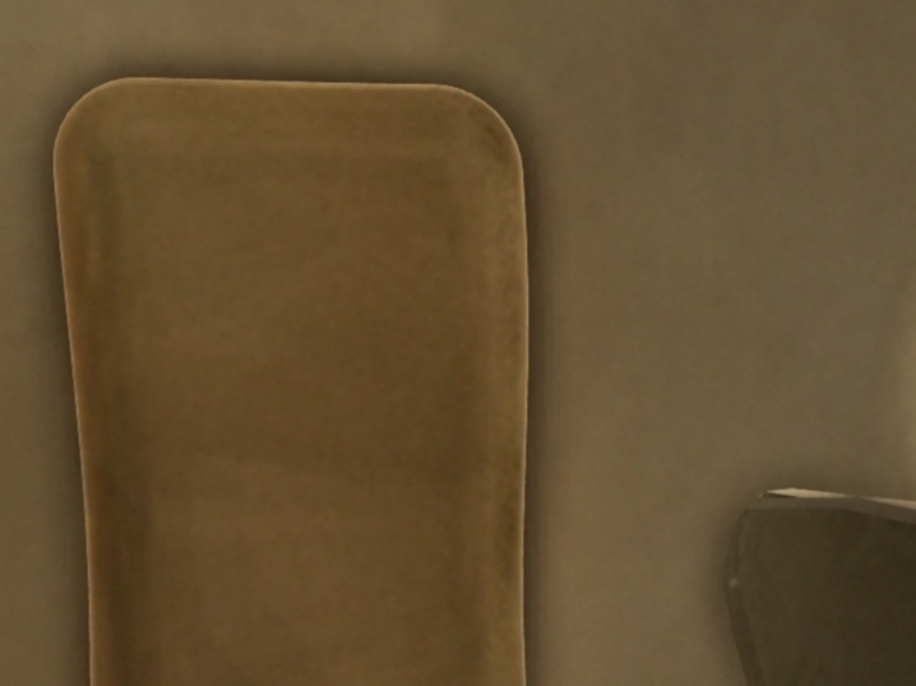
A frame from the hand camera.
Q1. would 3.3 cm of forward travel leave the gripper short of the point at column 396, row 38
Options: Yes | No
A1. Yes

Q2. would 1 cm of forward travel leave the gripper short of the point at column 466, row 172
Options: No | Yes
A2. Yes

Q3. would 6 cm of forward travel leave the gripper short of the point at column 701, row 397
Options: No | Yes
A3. No

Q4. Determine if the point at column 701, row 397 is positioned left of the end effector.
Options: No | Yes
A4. No

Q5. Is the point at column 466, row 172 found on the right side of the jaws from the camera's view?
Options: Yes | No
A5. Yes

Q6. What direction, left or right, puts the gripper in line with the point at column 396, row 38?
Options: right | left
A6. right

